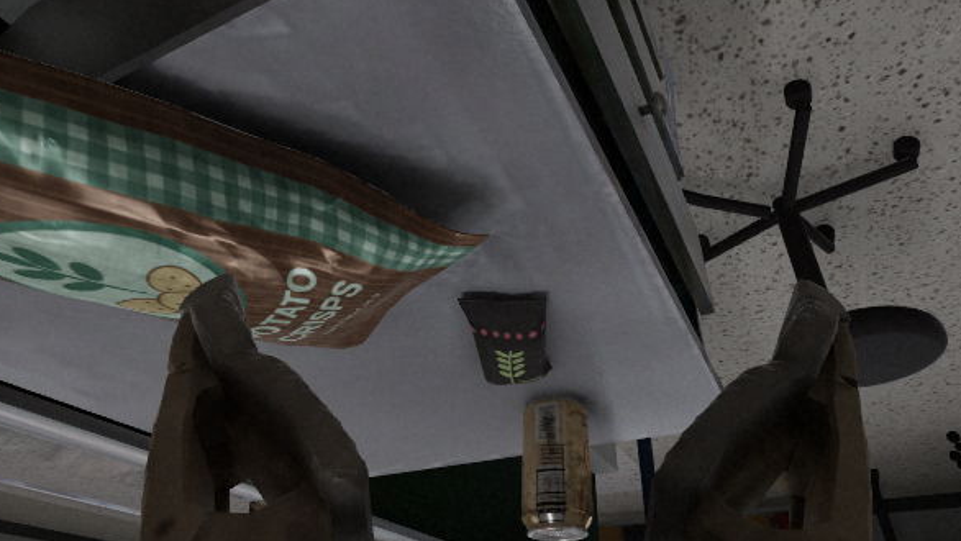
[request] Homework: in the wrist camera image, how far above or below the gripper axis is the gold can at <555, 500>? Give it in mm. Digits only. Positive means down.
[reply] 368
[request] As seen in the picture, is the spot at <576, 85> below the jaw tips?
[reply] no
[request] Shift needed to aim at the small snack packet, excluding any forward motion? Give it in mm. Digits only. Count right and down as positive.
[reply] [-12, 216]
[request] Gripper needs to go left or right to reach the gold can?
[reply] right
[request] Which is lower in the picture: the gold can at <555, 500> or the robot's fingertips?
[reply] the gold can at <555, 500>
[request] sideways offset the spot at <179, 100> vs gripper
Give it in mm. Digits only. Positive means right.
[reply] -172
